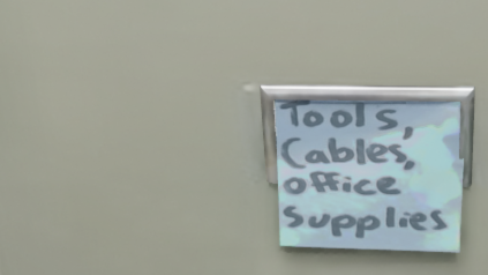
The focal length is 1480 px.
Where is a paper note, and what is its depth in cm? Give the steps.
Pixel: (383, 154)
Edge pixels: (278, 173), (462, 177)
Apparent span = √((462 − 278)² + (177 − 173)²) = 184 px
Physical span ≈ 7.6 cm
Depth = focal length × physical span ÷ apparent span = 1480 × 7.6 ÷ 184 = 61.1 cm
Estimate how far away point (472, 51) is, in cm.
57.8
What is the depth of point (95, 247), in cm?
67.6
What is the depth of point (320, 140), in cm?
61.4
